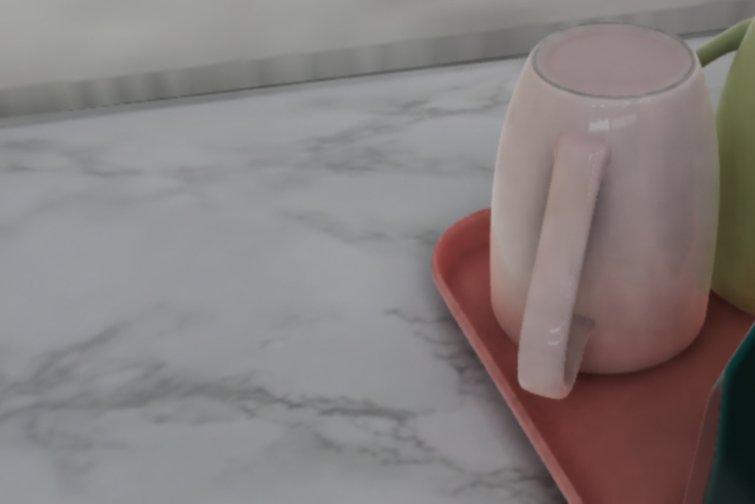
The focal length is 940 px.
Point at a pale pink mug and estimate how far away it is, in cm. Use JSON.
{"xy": [622, 104], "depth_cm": 27.8}
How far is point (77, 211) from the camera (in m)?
0.437
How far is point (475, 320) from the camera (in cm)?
35.6
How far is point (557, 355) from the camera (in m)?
0.284
